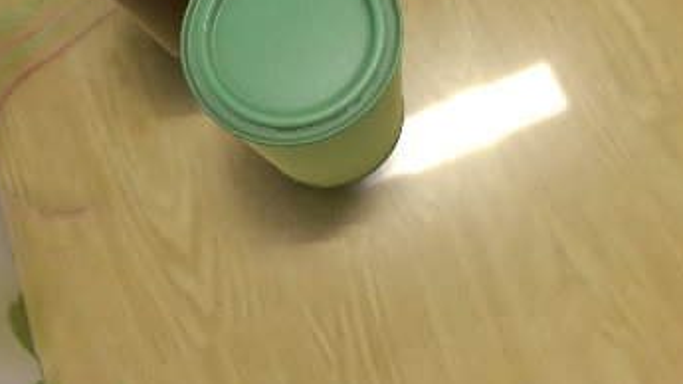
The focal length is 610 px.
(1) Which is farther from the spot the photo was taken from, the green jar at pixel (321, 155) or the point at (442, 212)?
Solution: point at (442, 212)
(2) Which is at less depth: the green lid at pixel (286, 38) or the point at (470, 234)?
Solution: green lid at pixel (286, 38)
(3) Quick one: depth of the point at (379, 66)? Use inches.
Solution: 10.4
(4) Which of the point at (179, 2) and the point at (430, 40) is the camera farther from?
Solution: point at (430, 40)
